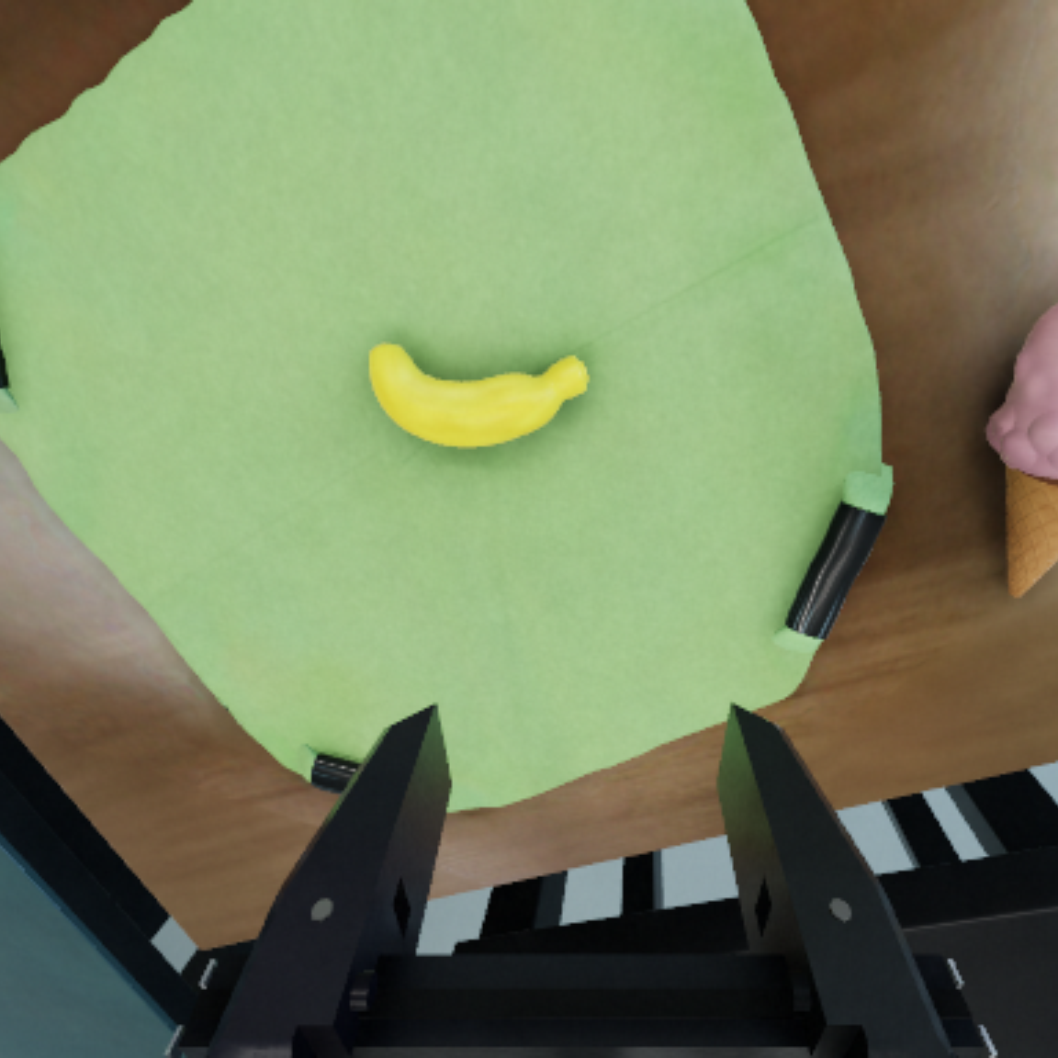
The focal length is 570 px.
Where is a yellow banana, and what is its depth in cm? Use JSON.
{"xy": [414, 398], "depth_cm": 18.3}
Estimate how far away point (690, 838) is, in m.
0.26
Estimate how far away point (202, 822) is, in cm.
28.9
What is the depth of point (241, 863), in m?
0.30
